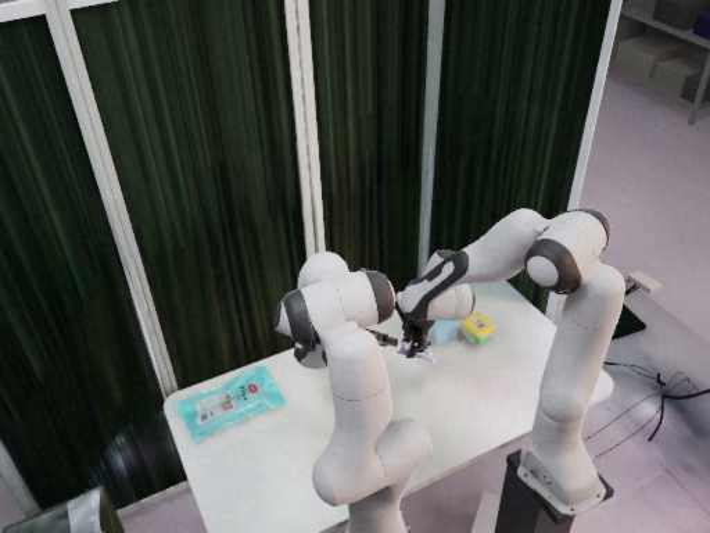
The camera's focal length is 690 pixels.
measured distance the teal wet wipes pack at (250, 387) to point (106, 225): 0.60 metres
point (106, 225) depth from viewpoint: 1.76 metres
point (468, 297) distance to camera: 1.66 metres
